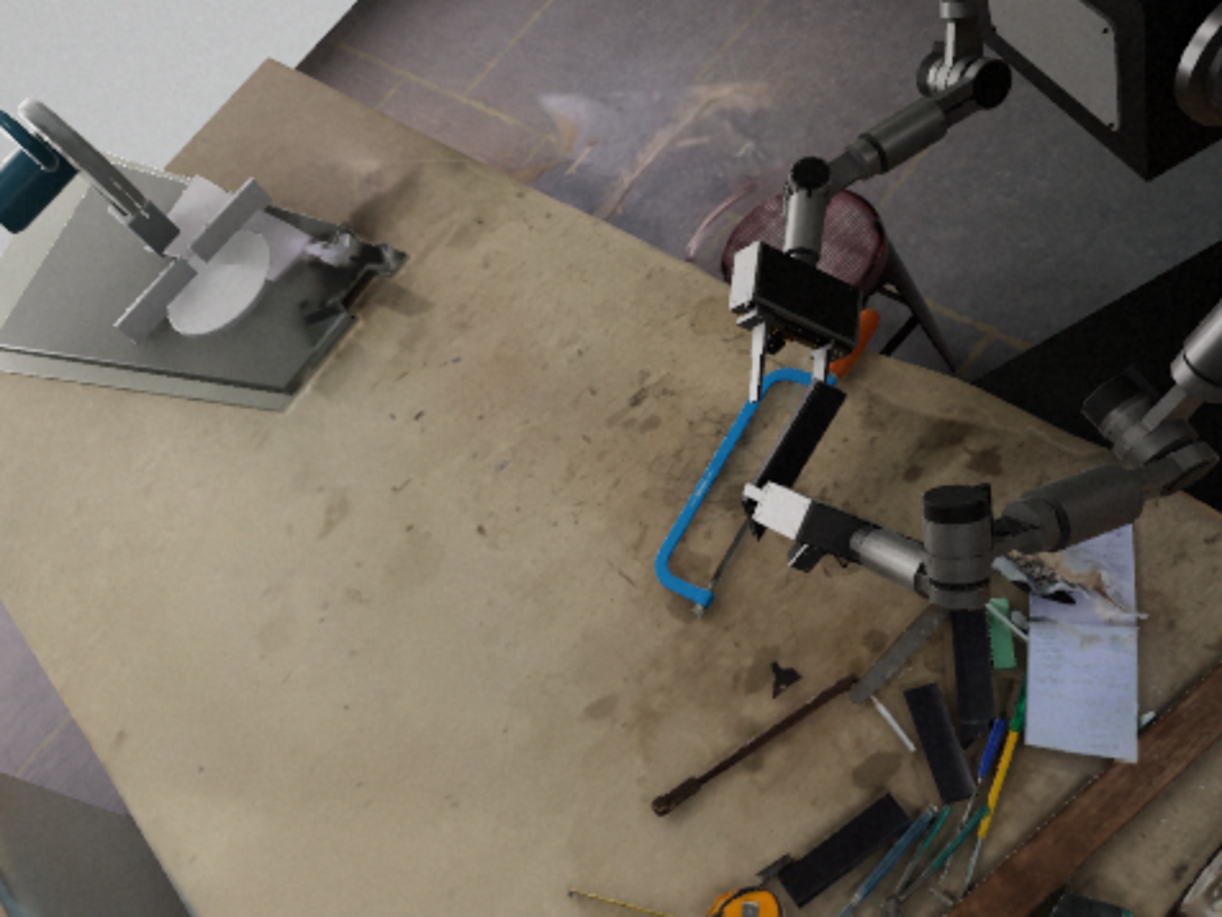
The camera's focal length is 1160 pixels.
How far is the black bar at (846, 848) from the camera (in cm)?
128.3
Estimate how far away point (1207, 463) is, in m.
1.080
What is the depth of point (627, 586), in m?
1.586
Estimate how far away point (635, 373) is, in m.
1.759
